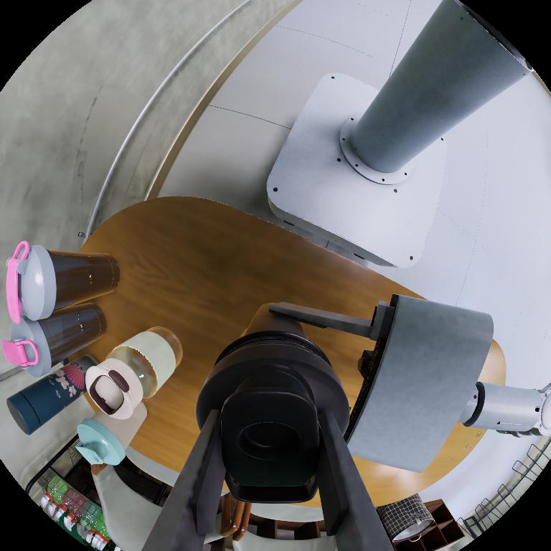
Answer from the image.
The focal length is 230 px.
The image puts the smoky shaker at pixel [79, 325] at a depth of 26.4 cm.
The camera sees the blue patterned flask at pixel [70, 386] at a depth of 24.8 cm.
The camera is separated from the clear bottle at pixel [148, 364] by 23.3 cm.
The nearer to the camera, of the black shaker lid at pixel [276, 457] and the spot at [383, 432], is the black shaker lid at pixel [276, 457].
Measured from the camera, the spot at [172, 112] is 68.5 cm away.
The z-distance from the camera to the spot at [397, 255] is 58.1 cm.
